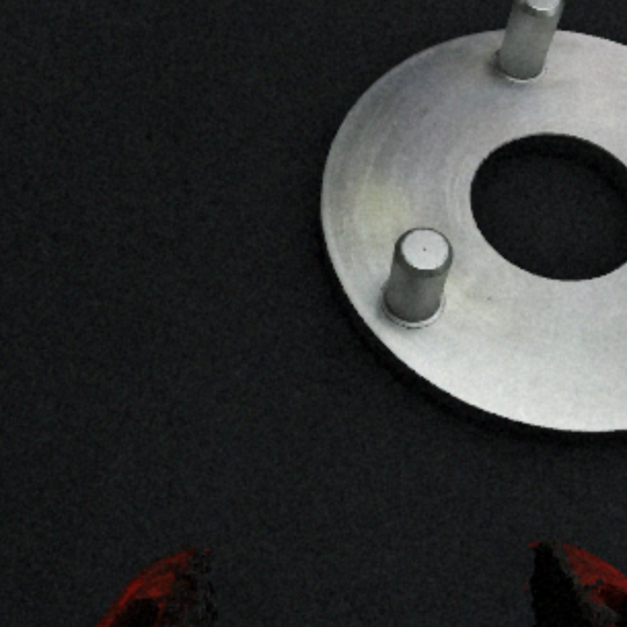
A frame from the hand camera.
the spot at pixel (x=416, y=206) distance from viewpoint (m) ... 0.211
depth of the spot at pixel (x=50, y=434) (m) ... 0.191
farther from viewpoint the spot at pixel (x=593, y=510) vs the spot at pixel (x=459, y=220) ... spot at pixel (x=459, y=220)
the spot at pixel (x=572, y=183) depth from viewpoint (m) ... 0.225
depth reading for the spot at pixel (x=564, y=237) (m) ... 0.216
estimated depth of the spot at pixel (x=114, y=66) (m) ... 0.247
